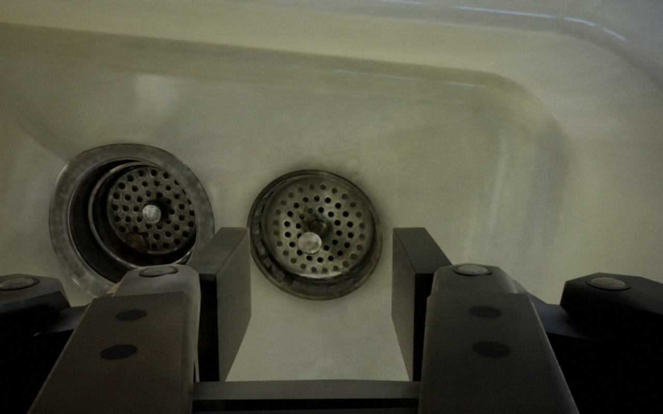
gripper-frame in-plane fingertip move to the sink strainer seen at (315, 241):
0.7cm to the left; 4.1cm down.
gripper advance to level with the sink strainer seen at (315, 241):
20.0cm.
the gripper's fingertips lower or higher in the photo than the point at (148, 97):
Lower.
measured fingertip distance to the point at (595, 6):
12.2cm.
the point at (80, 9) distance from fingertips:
19.3cm.
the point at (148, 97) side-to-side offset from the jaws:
11.2cm to the left.
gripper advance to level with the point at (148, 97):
24.6cm.
